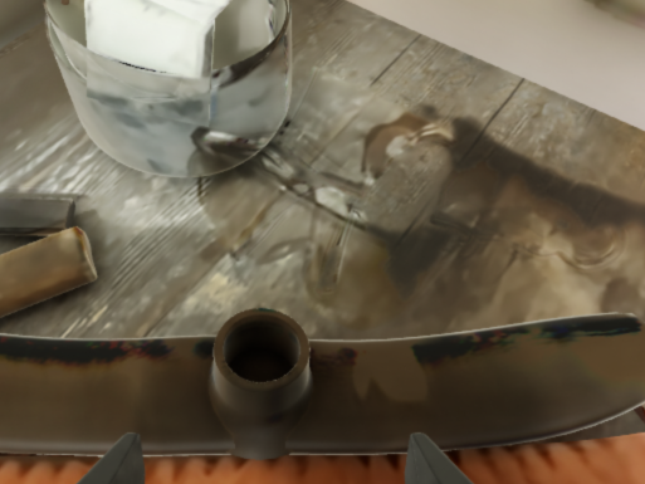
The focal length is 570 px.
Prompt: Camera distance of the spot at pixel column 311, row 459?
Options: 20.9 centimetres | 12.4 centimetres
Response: 20.9 centimetres

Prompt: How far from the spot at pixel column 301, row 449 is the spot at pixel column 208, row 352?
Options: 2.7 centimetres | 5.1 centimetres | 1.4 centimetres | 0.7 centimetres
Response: 5.1 centimetres

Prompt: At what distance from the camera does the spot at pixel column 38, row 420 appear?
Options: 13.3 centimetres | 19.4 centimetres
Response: 19.4 centimetres

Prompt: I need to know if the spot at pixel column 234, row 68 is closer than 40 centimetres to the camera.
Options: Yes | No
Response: Yes

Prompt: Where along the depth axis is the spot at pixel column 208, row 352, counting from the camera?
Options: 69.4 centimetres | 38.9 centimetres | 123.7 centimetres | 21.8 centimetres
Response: 21.8 centimetres

